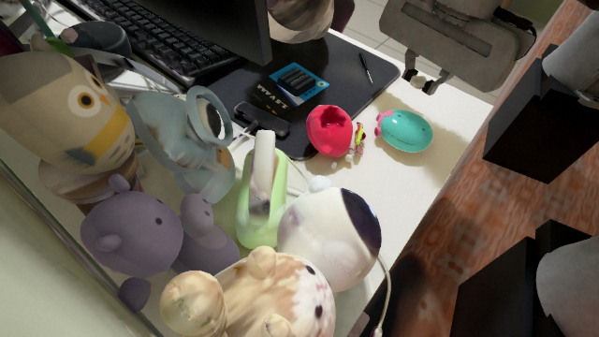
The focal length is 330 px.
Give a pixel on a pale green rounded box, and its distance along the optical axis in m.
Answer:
(254,192), 0.297 m

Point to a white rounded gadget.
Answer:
[315, 220]

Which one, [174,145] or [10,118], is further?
[174,145]

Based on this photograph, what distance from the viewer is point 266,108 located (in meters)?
0.501

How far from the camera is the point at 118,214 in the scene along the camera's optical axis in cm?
23.5

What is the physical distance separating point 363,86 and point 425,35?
0.412 ft

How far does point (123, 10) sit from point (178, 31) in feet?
0.365

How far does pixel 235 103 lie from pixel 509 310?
44.6 centimetres

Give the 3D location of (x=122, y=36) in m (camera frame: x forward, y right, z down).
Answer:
(0.522, -0.282, -0.211)

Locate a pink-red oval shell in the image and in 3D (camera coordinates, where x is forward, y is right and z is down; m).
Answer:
(327, 139), at (0.425, 0.036, -0.037)

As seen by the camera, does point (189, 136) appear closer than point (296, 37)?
Yes

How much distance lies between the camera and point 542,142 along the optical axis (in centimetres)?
64.7

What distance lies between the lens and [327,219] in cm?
28.5

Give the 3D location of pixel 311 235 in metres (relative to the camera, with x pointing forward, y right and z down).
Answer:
(0.283, 0.010, 0.058)

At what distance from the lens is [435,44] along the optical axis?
0.458m

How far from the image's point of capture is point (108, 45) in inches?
19.76

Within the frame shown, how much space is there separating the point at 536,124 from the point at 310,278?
24.15 inches

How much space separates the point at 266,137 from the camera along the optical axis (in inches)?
13.10

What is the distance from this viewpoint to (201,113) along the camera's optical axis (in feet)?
1.026
